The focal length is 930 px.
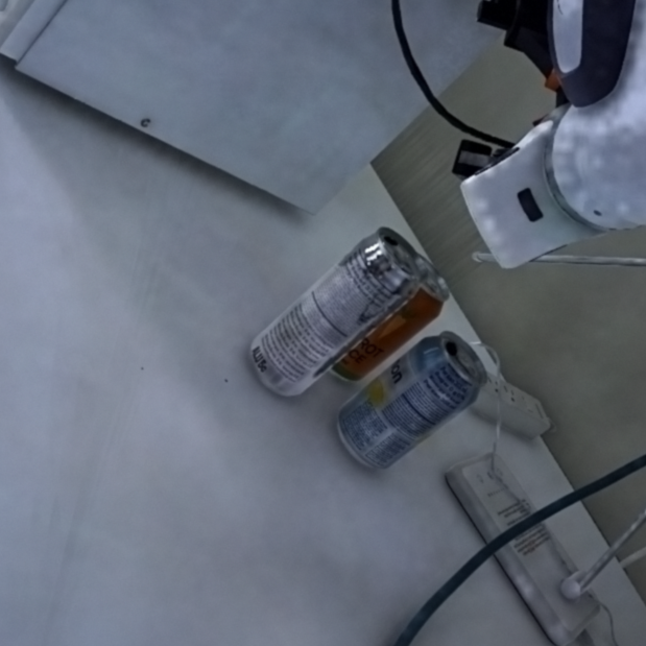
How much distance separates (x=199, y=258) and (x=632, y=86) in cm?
43.2

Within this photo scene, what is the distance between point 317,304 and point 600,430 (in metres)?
0.50

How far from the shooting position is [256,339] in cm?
75.5

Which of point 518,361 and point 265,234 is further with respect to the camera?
point 518,361

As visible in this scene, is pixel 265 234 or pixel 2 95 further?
pixel 265 234

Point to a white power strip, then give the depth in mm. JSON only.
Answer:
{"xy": [526, 423], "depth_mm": 1037}

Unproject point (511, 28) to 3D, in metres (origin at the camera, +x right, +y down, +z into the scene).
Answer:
(0.123, -0.191, 0.598)

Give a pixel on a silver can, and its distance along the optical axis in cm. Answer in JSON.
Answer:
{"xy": [300, 353], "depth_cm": 72.3}

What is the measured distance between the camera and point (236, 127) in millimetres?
869

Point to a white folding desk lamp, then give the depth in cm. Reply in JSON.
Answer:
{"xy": [540, 572], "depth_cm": 83.9}

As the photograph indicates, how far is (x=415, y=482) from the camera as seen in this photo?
0.82 m

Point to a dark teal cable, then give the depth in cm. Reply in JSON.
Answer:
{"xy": [544, 515], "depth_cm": 78.7}

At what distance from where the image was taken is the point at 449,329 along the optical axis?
1108 millimetres

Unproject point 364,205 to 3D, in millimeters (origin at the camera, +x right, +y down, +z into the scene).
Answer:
(53, -149, 1172)

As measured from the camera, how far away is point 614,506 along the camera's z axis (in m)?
1.04

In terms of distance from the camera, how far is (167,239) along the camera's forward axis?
2.567 ft

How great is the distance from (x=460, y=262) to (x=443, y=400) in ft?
1.62

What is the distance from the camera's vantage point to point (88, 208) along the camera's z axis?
2.390 feet

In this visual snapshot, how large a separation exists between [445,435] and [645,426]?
0.27 meters

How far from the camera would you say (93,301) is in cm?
66.0

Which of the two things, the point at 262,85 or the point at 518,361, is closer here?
the point at 262,85
